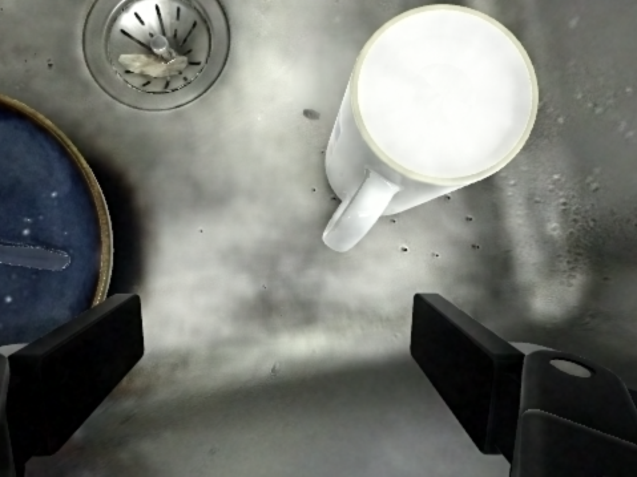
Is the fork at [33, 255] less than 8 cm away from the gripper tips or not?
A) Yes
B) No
B

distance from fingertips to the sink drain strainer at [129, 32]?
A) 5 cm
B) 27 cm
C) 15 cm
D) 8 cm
B

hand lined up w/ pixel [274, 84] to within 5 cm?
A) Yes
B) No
B

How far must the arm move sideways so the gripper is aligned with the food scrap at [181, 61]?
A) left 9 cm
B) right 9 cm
A

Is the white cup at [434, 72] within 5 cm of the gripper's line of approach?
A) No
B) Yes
A

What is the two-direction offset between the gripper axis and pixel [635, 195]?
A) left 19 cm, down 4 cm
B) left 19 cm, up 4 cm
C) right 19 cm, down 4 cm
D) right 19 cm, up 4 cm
D

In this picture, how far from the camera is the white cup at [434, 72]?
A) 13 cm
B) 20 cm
A

